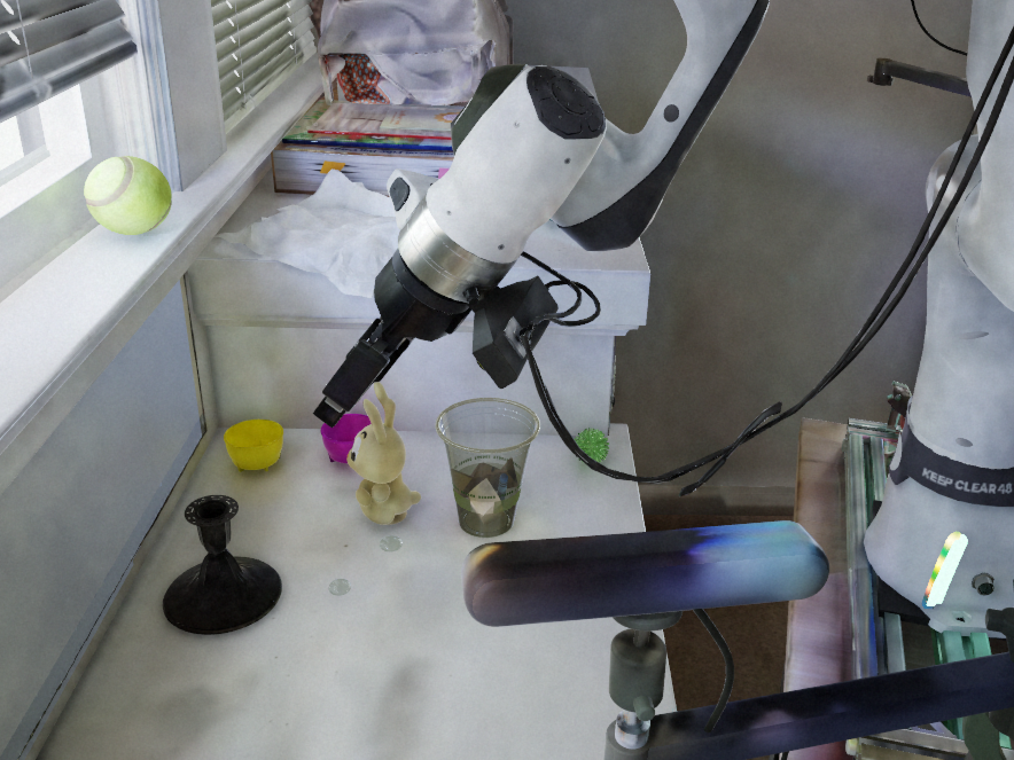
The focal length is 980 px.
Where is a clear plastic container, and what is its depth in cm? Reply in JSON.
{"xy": [490, 441], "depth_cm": 96.0}
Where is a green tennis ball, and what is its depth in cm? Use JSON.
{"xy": [137, 209], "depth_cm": 77.4}
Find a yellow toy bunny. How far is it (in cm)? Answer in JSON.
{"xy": [385, 494], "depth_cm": 90.6}
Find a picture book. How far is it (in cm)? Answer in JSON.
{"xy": [306, 123], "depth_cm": 122.1}
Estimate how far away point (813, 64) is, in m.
1.980
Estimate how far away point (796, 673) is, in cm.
83.9
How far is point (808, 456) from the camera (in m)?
1.150
